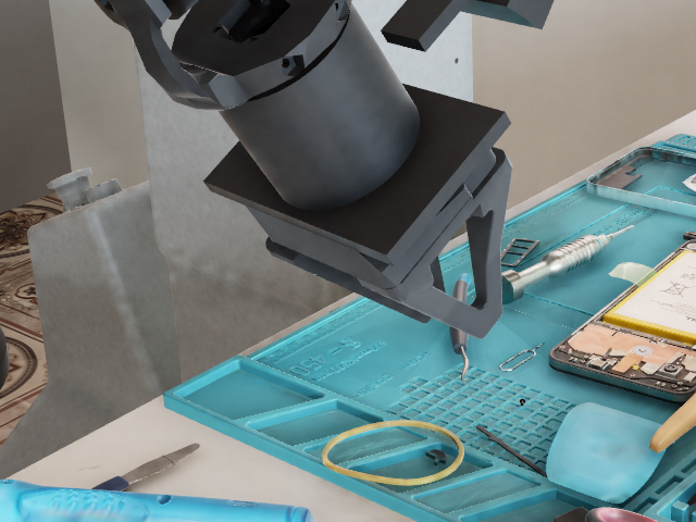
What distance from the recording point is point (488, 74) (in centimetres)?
224.6

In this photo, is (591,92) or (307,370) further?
(591,92)

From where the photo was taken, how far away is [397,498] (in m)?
0.604

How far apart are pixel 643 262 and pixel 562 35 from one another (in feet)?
4.484

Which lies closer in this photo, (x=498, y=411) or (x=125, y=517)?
(x=125, y=517)

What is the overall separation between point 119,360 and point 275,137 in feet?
2.561

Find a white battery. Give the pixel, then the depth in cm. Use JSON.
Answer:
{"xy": [693, 312], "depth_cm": 73.3}

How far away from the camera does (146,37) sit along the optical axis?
43.8 centimetres

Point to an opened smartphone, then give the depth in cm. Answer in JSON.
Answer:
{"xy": [587, 356], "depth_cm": 69.9}

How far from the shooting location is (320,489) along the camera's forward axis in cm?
62.6

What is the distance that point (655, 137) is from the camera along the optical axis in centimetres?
99.8

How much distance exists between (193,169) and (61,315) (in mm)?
320

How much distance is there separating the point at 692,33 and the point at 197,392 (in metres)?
1.438

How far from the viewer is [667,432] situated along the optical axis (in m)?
0.624

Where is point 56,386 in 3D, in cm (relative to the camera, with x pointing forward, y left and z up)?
(131.3, 25.8, -11.1)

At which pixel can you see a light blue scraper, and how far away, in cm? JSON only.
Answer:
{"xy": [622, 456], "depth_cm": 62.2}

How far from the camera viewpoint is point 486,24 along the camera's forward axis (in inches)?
87.25

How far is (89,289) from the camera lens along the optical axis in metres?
1.227

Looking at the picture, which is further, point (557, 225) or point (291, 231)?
point (557, 225)

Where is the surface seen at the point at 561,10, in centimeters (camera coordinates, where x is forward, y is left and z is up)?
(211.6, -30.5, 35.8)

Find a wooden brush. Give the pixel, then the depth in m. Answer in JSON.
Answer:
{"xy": [686, 412], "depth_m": 0.636}
